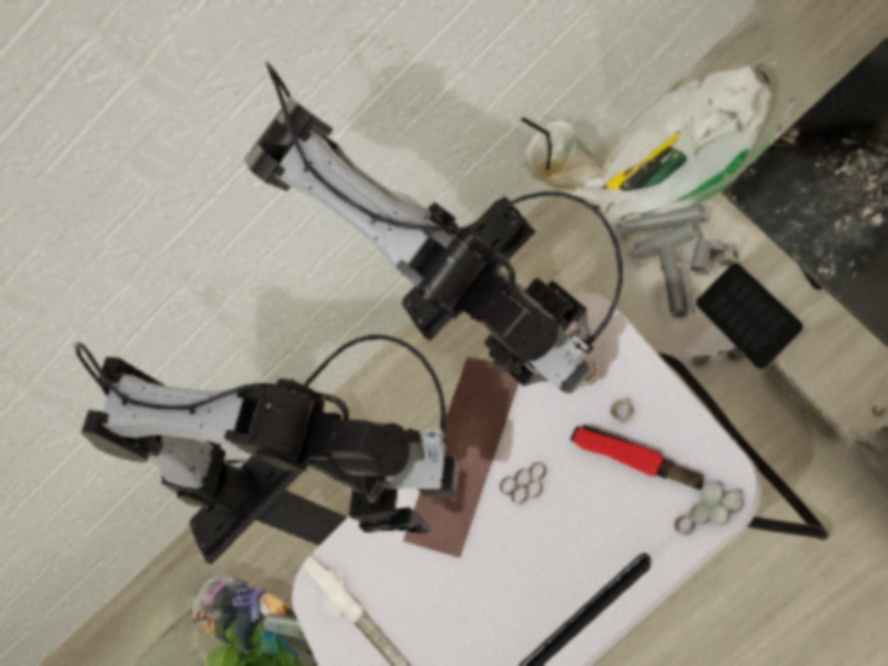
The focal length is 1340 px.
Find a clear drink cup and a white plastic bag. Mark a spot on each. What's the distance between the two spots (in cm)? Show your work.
Clear drink cup: at (576, 170), depth ≈ 200.1 cm
White plastic bag: at (718, 146), depth ≈ 193.1 cm
Offset across the image ≈ 20.0 cm
Depth offset = 200.1 - 193.1 = 7.0 cm
Total distance = √(offset across the image² + depth offset²) = √(20.0² + 7.0²) = 21.2 cm
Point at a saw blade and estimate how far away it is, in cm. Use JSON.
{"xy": [328, 578], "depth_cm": 176.7}
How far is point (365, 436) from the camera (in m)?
1.381
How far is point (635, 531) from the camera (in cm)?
152.5
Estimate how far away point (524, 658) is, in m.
1.550
